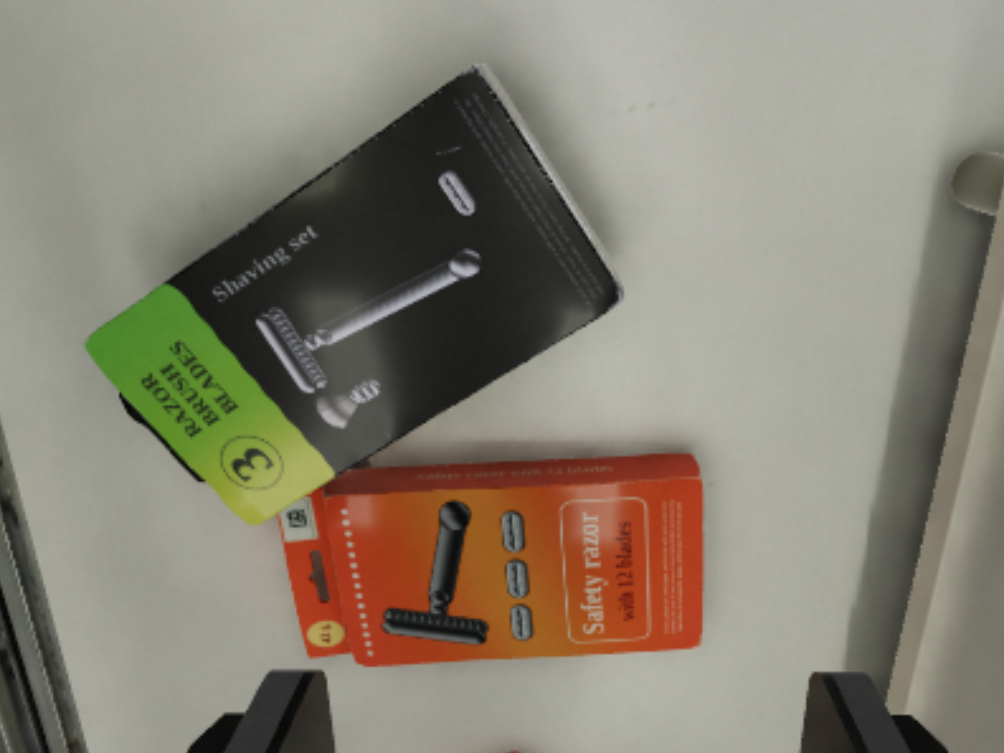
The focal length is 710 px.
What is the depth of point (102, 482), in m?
0.35
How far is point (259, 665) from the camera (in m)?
0.39
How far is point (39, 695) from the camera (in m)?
0.41
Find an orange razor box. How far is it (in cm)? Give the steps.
Pixel: (559, 536)
Edges: (289, 571), (701, 551)
Apparent size = sqrt((701 - 289)**2 + (571 - 551)**2) = 412 px
Real size ~ 20.0 cm
Distance from the camera = focal length * real size / apparent size = 710 * 20.0 / 412 = 34.5 cm
